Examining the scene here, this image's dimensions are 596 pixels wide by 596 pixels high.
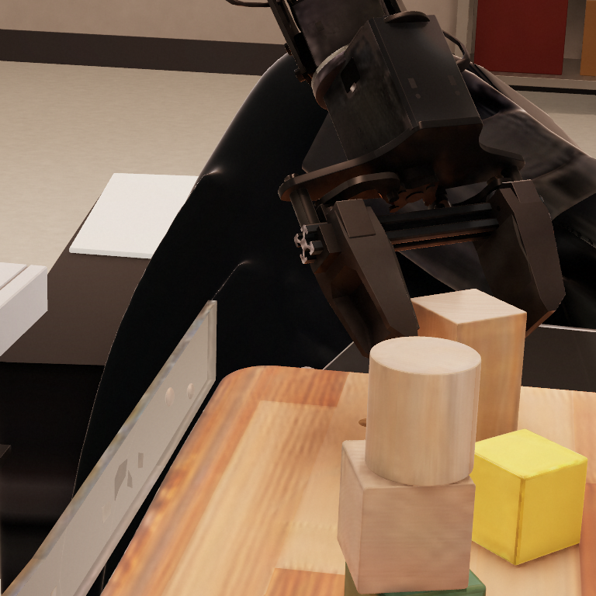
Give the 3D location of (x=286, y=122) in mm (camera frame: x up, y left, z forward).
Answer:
(80, 5, 671)

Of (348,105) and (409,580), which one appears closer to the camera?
(409,580)

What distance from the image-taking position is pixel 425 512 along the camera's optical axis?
0.372 meters

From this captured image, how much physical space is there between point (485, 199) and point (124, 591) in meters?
0.204

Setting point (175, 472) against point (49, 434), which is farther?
point (49, 434)

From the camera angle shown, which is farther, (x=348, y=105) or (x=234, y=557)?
(x=348, y=105)

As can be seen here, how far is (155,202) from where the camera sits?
41.83 inches

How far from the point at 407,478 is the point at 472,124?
0.172 metres

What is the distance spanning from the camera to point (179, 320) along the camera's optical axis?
2.306 ft

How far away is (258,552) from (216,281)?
253 mm

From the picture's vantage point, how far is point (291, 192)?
50.2 cm

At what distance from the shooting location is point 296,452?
53.1cm

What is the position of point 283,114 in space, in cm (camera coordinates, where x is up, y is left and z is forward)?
(8.3, 0.7, 67.0)

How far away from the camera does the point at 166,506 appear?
1.594 ft

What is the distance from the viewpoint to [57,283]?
0.883m

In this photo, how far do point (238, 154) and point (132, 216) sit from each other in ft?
1.163

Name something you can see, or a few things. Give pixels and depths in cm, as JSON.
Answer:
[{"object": "wooden cylinder", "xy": [417, 407], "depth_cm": 36.2}, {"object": "wooden cube", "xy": [410, 523], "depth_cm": 37.2}]

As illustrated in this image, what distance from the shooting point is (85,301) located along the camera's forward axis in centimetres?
85.3
